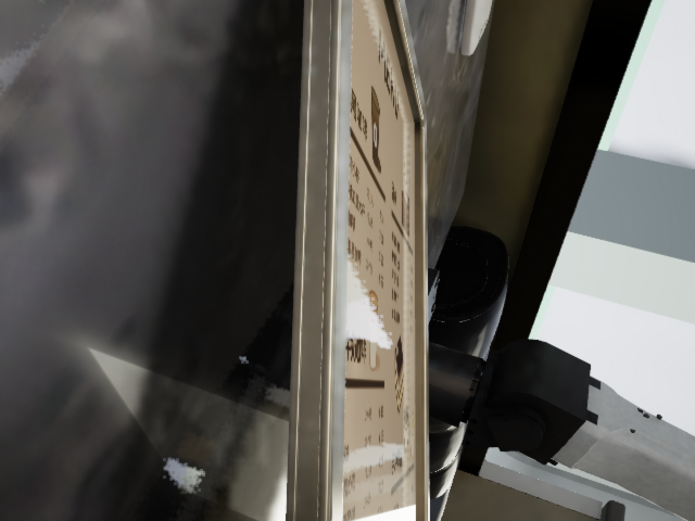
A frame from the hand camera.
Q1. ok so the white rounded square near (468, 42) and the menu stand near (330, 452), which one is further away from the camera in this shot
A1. the white rounded square

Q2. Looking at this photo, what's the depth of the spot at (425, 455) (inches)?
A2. about 12.2 in

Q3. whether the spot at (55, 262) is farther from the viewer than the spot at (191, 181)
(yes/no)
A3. no

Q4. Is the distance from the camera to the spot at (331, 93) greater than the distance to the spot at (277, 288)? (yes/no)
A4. no

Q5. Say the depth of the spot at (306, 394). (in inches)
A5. about 4.6 in

